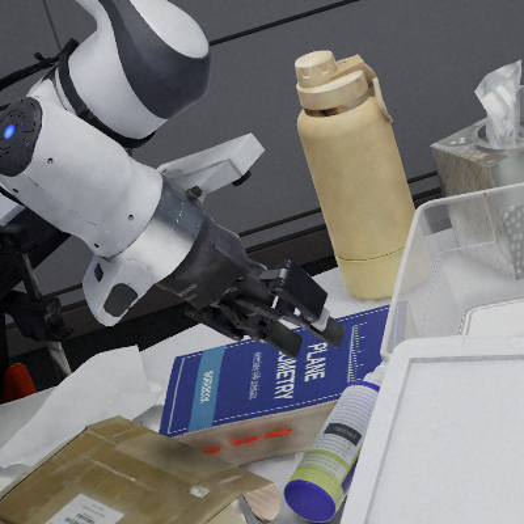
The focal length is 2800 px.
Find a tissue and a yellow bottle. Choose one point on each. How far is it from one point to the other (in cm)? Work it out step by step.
Tissue: pixel (502, 100), depth ≈ 277.9 cm
Yellow bottle: pixel (354, 161), depth ≈ 279.8 cm
Difference across the image ≈ 15.9 cm
Depth difference = 279.8 - 277.9 = 1.9 cm
Total distance = √(difference across the image² + depth difference²) = √(15.9² + 1.9²) = 16.0 cm
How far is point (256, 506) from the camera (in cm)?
242.7
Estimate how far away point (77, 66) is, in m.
2.348
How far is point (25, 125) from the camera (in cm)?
228.2
